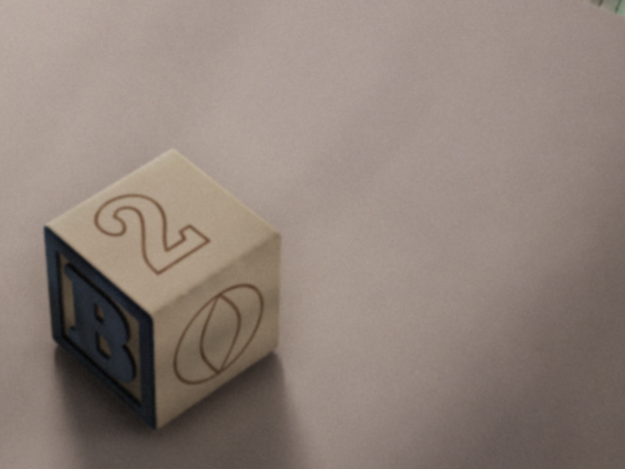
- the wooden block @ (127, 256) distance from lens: 38 cm
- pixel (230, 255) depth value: 38 cm
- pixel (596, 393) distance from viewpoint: 40 cm
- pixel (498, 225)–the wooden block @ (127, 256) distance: 9 cm
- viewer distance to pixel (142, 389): 39 cm
